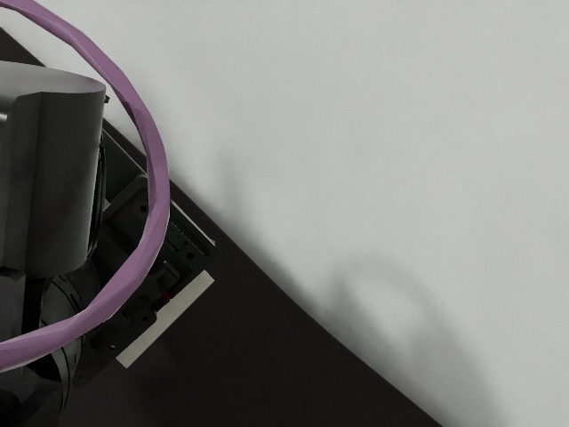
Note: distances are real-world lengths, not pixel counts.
1. How far do you reckon point column 40, row 342 is from point column 117, row 238? Tell me briefly.
Best guess: 16.2cm.
2. Based on this photo, what's the distance between point column 131, row 406 and point column 76, row 126? Tell me briefly.
Approximately 32.5cm.
3. Of point column 131, row 406 and point column 27, row 411, which has the smaller depth? Tell me briefly.
Point column 27, row 411 is closest.
4. What distance is point column 117, row 238 from the camera at? Tell me briefly.
It's about 38.6cm away.
5. Point column 54, row 414 and point column 437, row 122: distance? Tell me briefly.
About 28.4cm apart.
6. Camera distance of point column 40, row 342? Tell me briefly.
That's 22.6cm.
7. Where along the depth axis is point column 76, row 126, counting from the camera? Tell me briefly.
It's 26.8cm away.
